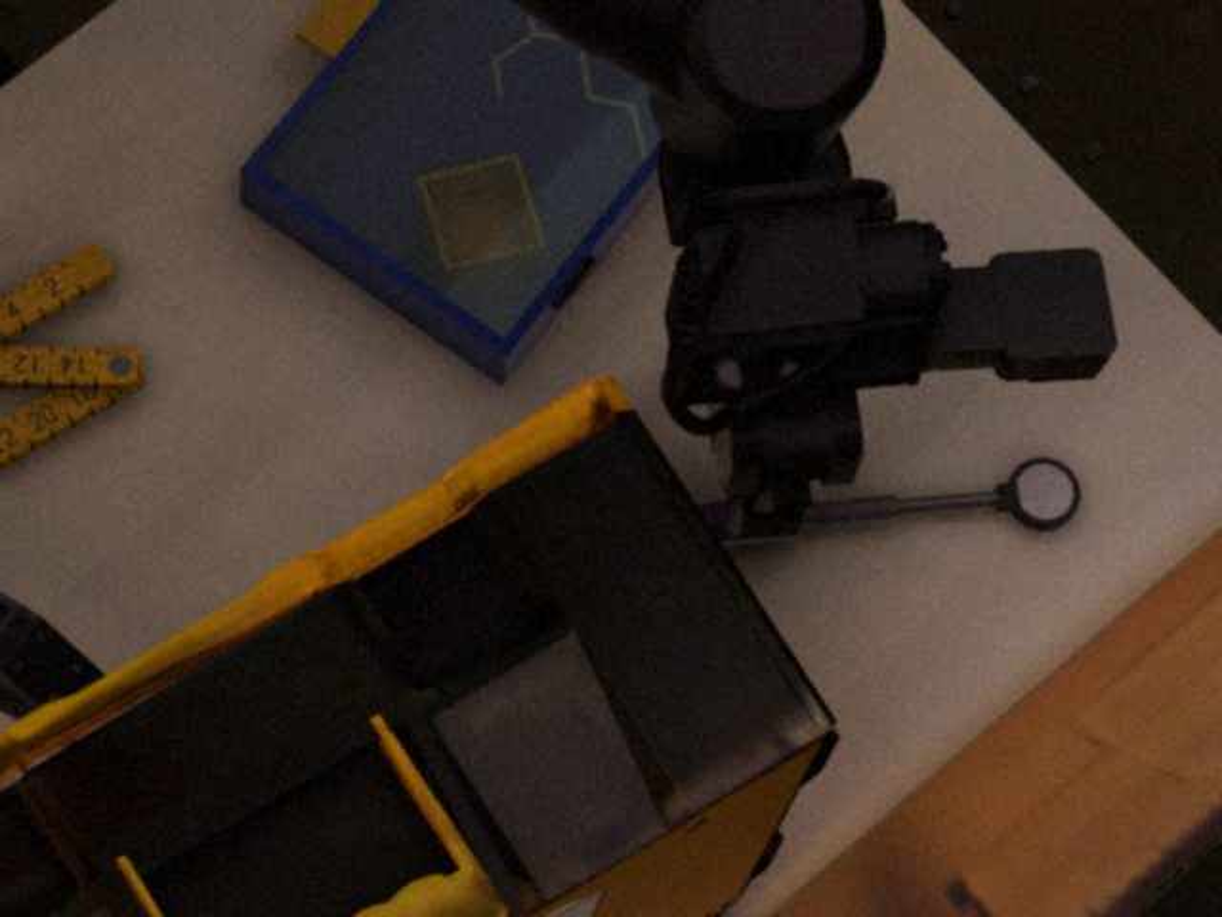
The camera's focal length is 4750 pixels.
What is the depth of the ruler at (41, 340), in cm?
212.5
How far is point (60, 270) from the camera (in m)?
2.072
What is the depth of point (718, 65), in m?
1.770
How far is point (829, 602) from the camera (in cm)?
206.2
